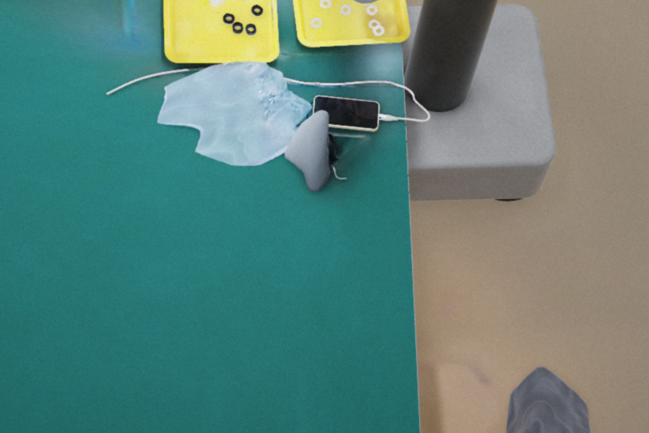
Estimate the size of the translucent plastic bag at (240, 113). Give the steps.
Real size ≈ 28.3 cm
Opposite edges: (182, 78), (288, 142)
Size in the image = √((288 − 182)² + (142 − 78)²) = 124 px
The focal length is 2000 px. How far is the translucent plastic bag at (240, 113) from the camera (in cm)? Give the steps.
Depth = focal length × real size / size in the image = 2000 × 28.3 / 124 = 456.5 cm
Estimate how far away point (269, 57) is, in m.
4.547
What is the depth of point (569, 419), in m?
4.889
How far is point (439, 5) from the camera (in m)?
4.690
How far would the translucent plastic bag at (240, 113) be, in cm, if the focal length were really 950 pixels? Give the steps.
Depth = focal length × real size / size in the image = 950 × 28.3 / 124 = 216.8 cm
